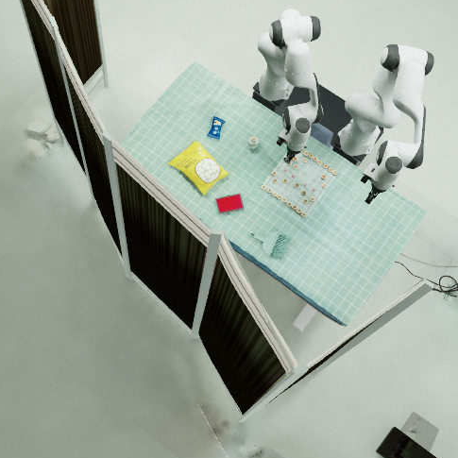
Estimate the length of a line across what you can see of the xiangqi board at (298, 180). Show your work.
True size ≈ 26.4 cm
Endpoints: (277, 165), (321, 196)
Apparent size = √((321 - 277)² + (196 - 165)²) = 54 px
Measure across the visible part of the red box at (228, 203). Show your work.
True size ≈ 12.7 cm
Endpoints: (217, 207), (242, 200)
Apparent size = √((242 - 217)² + (207 - 200)²) = 26 px
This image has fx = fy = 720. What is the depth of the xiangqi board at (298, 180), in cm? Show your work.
Depth = focal length × true size / apparent size = 720 × 26.4 / 54 = 352.0 cm
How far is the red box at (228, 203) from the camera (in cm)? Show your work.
Depth = focal length × true size / apparent size = 720 × 12.7 / 26 = 351.7 cm
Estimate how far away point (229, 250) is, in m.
2.39
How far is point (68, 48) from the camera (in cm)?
382.0
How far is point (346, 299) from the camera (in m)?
3.39
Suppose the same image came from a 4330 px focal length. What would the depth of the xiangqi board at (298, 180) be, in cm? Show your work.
Depth = focal length × true size / apparent size = 4330 × 26.4 / 54 = 2116.9 cm
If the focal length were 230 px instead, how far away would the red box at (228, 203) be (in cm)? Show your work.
Depth = focal length × true size / apparent size = 230 × 12.7 / 26 = 112.3 cm
